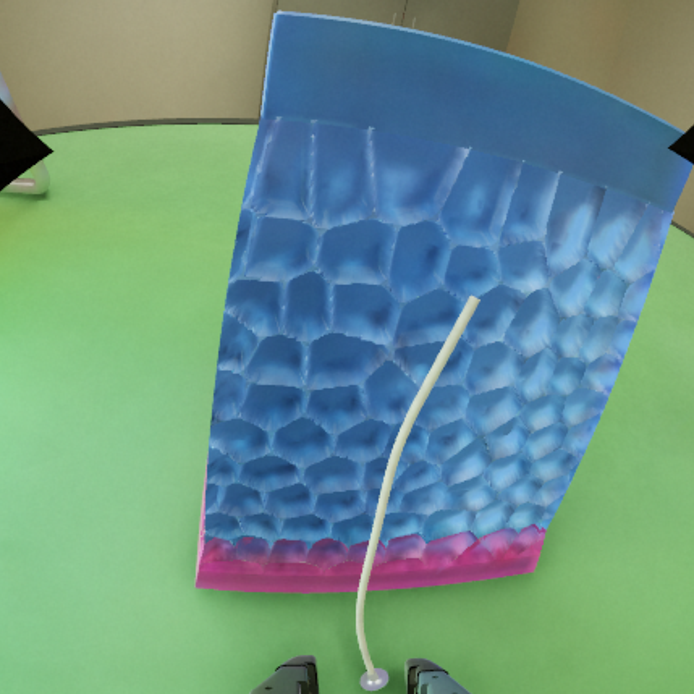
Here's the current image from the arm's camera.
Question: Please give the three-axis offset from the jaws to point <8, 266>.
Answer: left by 247 millimetres, up by 164 millimetres, forward by 126 millimetres

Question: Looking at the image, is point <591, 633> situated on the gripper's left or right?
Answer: right

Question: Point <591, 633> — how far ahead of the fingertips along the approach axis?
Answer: 35 millimetres

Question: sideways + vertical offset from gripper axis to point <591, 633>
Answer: right by 96 millimetres, down by 21 millimetres

